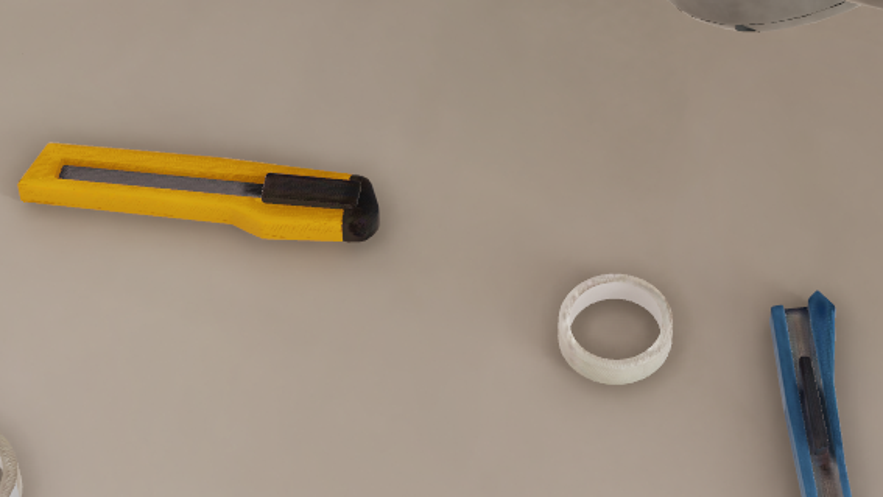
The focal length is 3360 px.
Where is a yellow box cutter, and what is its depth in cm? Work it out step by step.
Location: (119, 187)
Edges: (26, 170), (379, 215)
Size in pixels = √((379 - 26)² + (215 - 170)²) = 356 px
Real size ≈ 14.6 cm
Distance from the camera = focal length × real size / size in pixels = 3360 × 14.6 / 356 = 137.8 cm
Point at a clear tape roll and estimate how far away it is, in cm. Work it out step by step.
Location: (598, 287)
Edges: (559, 329), (672, 329)
Size in pixels = 672 - 559 = 113 px
Real size ≈ 4.5 cm
Distance from the camera = focal length × real size / size in pixels = 3360 × 4.5 / 113 = 133.8 cm
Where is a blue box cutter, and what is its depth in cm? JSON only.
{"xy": [798, 348], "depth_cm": 132.9}
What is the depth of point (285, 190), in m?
1.362
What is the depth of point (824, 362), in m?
1.322
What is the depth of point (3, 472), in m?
1.298
